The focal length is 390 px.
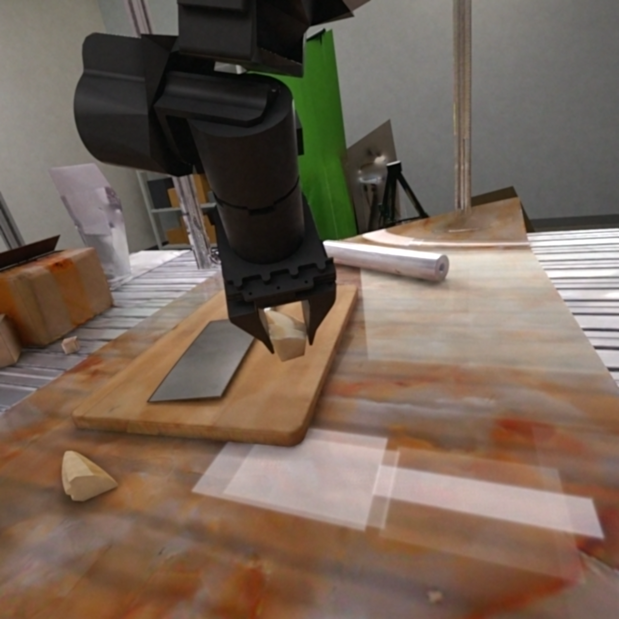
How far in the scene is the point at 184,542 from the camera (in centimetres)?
25.6

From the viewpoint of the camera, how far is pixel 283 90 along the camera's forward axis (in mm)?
211

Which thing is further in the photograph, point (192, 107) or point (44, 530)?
point (44, 530)

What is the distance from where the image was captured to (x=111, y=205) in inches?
32.39

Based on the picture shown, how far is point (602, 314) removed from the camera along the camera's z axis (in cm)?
45.6

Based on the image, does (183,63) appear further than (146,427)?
No

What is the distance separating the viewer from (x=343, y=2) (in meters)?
0.20

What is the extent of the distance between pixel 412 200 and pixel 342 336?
177.2cm

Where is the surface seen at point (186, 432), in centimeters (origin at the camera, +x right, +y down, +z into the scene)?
(-10.8, 10.8, 34.6)

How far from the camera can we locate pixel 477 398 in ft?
1.14

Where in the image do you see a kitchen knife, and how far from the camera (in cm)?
[197,371], 41.7 cm

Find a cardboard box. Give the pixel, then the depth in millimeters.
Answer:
(72,296), 637 millimeters

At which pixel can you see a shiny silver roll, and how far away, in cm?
(425, 266), 59.9 cm

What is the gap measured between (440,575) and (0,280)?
635 mm

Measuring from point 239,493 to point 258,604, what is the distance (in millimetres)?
80

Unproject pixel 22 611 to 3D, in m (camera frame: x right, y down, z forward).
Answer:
(-0.167, 0.176, 0.229)

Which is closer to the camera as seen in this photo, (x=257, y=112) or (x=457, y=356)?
(x=257, y=112)

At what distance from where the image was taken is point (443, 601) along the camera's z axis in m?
0.20

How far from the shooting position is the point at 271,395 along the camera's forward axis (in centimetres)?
36.6

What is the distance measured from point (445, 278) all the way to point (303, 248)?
0.40 m
